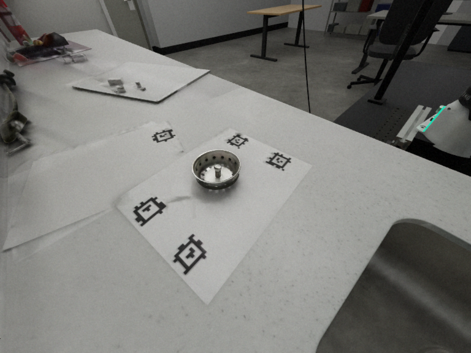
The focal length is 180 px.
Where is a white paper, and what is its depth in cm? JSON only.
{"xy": [176, 216], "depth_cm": 27.5}
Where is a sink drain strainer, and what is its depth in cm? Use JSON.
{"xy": [213, 176], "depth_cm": 32.4}
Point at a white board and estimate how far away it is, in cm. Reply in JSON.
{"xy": [151, 79], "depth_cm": 66.8}
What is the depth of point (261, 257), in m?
0.23
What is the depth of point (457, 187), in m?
0.30
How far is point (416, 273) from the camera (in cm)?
31.8
